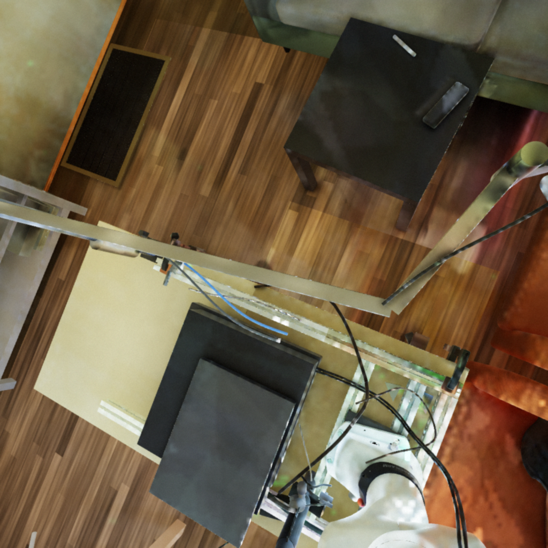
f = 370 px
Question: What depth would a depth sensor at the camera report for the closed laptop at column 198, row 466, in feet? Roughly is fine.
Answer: 3

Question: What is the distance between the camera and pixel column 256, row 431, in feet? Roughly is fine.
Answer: 3

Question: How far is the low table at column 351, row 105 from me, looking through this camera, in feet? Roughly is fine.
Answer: 4

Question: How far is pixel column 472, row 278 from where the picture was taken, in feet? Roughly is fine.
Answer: 5

